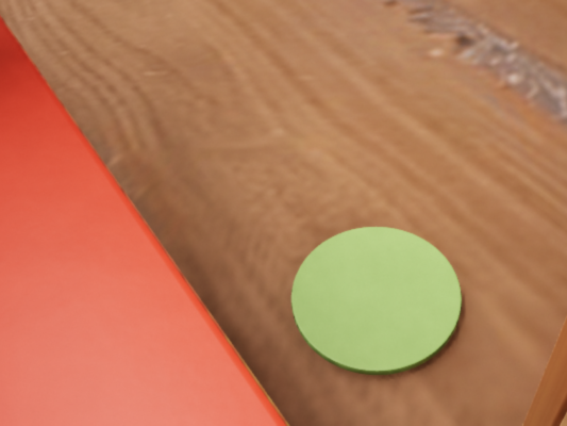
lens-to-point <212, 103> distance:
23 centimeters
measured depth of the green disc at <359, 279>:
17 centimeters
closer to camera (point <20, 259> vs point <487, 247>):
point <20, 259>
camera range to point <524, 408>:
15 centimeters
